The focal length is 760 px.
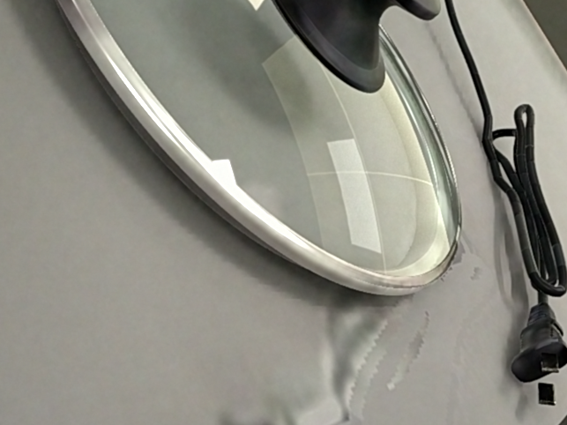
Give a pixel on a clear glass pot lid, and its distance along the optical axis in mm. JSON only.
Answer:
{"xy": [272, 49], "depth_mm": 219}

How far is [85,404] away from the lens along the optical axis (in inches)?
5.59

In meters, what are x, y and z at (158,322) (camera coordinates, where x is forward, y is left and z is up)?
(0.167, 0.027, -0.024)

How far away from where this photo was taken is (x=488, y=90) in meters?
0.50

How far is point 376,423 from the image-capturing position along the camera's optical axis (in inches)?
8.01

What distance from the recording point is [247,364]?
17.9 cm

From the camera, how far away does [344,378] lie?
0.20m

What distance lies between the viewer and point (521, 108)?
0.42 meters

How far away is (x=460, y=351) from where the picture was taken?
0.26 meters

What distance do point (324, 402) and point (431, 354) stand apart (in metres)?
0.07

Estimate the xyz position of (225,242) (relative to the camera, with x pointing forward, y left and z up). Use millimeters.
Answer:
(199, 15, -8)

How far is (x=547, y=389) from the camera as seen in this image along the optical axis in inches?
10.80

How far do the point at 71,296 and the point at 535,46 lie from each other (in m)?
0.67

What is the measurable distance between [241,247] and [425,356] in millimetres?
79
